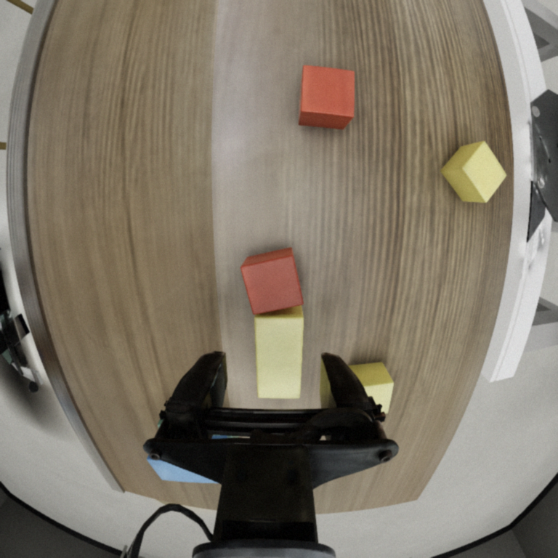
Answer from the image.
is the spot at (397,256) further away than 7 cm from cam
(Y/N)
Y
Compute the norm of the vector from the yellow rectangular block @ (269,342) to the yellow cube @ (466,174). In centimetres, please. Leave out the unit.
15.6
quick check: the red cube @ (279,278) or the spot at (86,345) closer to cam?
red cube @ (279,278)
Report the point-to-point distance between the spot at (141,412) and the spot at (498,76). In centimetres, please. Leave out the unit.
42.8
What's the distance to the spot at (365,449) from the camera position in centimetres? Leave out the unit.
8.8
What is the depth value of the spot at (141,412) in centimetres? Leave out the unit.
21.6
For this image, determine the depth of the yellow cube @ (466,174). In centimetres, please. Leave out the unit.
13.0
